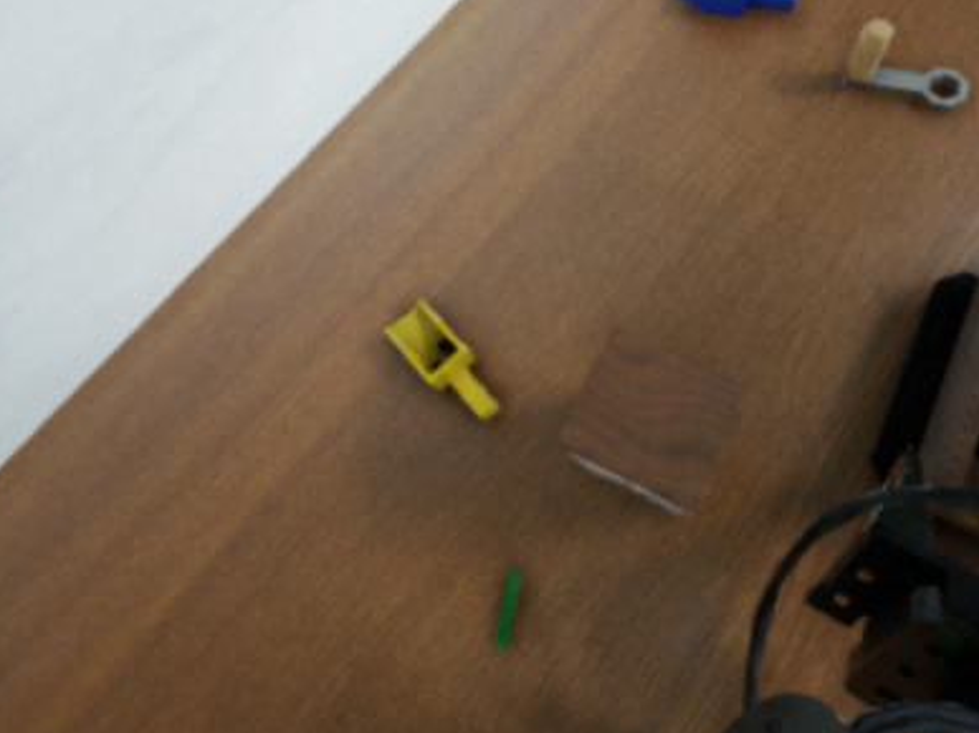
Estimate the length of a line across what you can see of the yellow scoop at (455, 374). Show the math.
Actual size ≈ 8.1 cm
Opposite edges: (404, 316), (490, 415)
Size in pixels = √((490 − 404)² + (415 − 316)²) = 131 px
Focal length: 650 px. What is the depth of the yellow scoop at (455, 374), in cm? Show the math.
Depth = focal length × actual size ÷ size in pixels = 650 × 8.1 ÷ 131 = 40.2 cm
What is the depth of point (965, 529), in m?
0.328
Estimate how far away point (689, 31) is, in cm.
46.4
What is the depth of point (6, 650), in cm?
36.2
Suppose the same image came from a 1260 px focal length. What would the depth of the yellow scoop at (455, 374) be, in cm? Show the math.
Depth = focal length × actual size ÷ size in pixels = 1260 × 8.1 ÷ 131 = 77.9 cm
